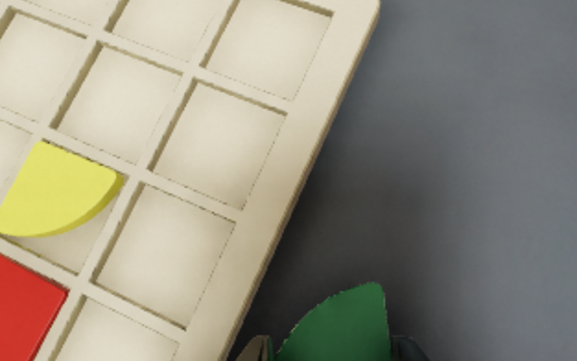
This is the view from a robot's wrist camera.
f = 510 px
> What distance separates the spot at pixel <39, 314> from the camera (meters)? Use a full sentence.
From the viewpoint of this photo, the spot at pixel <39, 314> is 0.120 m away.
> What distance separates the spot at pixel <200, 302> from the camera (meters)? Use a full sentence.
From the viewpoint of this photo, the spot at pixel <200, 302> is 0.117 m away.
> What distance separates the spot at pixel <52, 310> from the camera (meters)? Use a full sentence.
From the viewpoint of this photo, the spot at pixel <52, 310> is 0.120 m away.
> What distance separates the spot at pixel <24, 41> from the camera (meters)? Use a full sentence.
From the viewpoint of this photo, the spot at pixel <24, 41> is 0.144 m away.
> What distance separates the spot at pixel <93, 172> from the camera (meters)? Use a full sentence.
From the viewpoint of this photo, the spot at pixel <93, 172> is 0.127 m away.
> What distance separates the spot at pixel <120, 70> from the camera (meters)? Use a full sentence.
From the viewpoint of this photo, the spot at pixel <120, 70> is 0.138 m away.
